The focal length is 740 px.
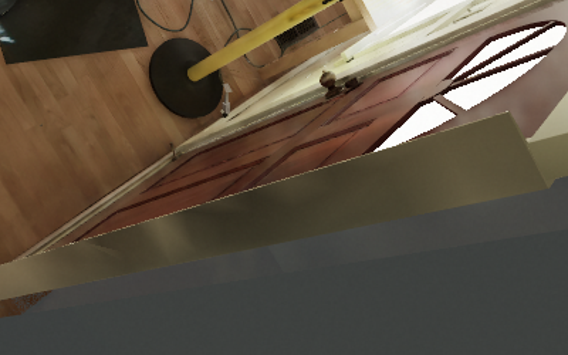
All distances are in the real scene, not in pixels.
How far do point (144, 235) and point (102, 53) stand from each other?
1539mm

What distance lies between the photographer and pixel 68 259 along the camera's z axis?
6.088 ft

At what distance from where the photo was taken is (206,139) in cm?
286.4

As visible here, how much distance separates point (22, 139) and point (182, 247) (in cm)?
138.6

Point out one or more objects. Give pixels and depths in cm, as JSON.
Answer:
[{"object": "yellow barrier post", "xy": [188, 75], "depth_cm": 306.1}, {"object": "black mat", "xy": [90, 3], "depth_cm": 290.7}]

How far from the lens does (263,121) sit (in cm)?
257.6

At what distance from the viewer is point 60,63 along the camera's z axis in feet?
9.13

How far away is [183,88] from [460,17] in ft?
4.20

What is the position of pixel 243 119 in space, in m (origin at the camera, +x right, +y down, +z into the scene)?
(-0.146, -0.209, 2.665)

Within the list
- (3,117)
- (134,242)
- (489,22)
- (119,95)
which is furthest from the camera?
(119,95)

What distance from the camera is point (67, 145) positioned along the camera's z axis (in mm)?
2740

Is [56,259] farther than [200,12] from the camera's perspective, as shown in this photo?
No

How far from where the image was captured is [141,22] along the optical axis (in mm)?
3046

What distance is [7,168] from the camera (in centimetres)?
258.6

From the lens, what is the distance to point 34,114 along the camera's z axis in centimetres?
268.3

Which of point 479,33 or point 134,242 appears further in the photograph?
point 479,33

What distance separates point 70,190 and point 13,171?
0.703 feet

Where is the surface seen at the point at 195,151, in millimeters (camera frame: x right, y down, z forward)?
(-344, -103, 2863)
